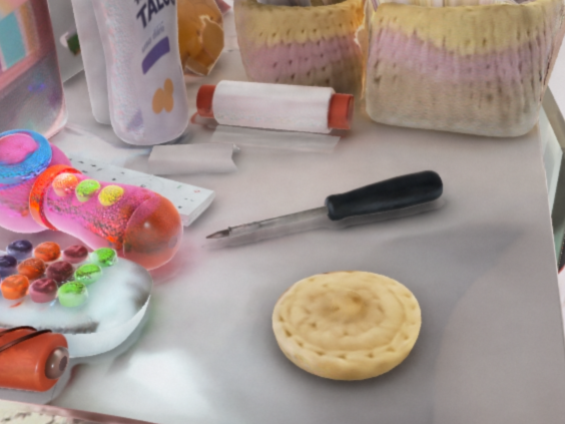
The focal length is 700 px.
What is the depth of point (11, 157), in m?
0.426
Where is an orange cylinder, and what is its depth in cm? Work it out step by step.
Location: (31, 366)
Edges: (16, 388), (17, 326)
Size in the image = sqrt((17 - 16)^2 + (388 - 326)^2) = 62 px
Real size ≈ 3.1 cm
Depth = focal length * real size / size in the image = 700 * 3.1 / 62 = 35.0 cm
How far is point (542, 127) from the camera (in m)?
0.683
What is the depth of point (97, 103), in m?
0.609
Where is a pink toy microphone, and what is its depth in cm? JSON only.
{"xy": [6, 170], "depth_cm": 42.2}
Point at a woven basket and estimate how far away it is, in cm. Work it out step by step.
Location: (468, 71)
Edges: (368, 33), (562, 40)
Size in the image = sqrt((562 - 368)^2 + (40 - 33)^2) = 194 px
Real size ≈ 15.9 cm
Depth = focal length * real size / size in the image = 700 * 15.9 / 194 = 57.4 cm
